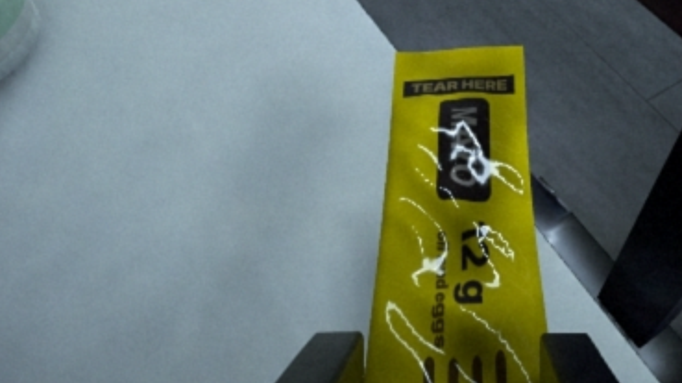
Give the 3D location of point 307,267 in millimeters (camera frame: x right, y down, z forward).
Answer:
(-8, 20, 180)

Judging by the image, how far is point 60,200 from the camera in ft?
0.671

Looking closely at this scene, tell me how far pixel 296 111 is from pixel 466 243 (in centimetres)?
11.1

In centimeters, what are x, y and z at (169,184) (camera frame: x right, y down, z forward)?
(-5.0, -0.3, 20.1)

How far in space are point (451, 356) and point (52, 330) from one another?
0.407 ft

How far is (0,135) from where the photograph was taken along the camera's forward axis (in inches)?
8.69

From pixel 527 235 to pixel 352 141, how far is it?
0.316ft

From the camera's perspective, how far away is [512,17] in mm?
1328

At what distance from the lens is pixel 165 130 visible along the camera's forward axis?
0.695 feet

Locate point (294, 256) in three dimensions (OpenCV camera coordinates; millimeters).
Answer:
(-11, 17, 182)

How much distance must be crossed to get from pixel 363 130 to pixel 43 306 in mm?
98

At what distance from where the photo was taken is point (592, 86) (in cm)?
120.1

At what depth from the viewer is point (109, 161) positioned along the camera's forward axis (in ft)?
0.685

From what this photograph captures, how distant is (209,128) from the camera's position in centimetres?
20.9

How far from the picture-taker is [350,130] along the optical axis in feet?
0.657

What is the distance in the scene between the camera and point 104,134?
21.5cm
